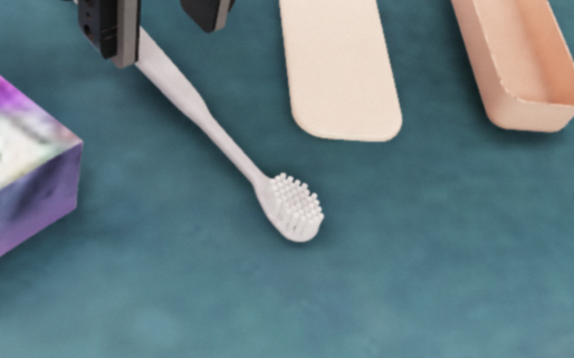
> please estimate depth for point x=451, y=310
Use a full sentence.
Point x=451, y=310 has a depth from the camera of 28.0 cm.
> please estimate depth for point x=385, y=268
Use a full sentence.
Point x=385, y=268 has a depth from the camera of 28.6 cm.
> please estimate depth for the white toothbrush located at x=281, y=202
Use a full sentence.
The white toothbrush located at x=281, y=202 has a depth from the camera of 27.9 cm.
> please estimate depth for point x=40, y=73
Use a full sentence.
Point x=40, y=73 has a depth from the camera of 30.8 cm.
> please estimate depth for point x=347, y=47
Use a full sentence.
Point x=347, y=47 has a depth from the camera of 35.0 cm.
